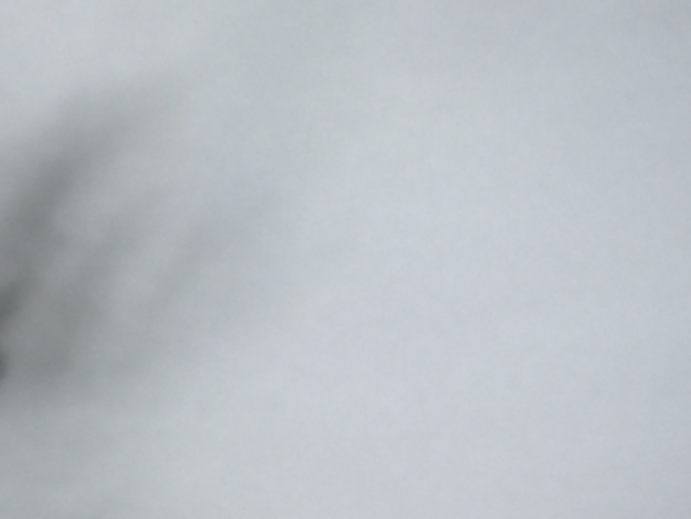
Comparing how far point (175, 466) and point (462, 19) are from the camera, the farther is point (462, 19).
In this image, point (140, 33) is behind point (376, 280) by roughly 13.9 cm.
Measured from the camera, point (56, 349) is 62.5 cm away.
The camera is separated from point (76, 124) by 70.5 cm.
The direct distance between point (175, 466) and point (376, 280) works out to 11.2 cm.
Measured in 3D, the distance from point (462, 19) to point (610, 275) is 16.3 cm.
A straight line from point (56, 349) to point (76, 124) would be 13.4 cm long.
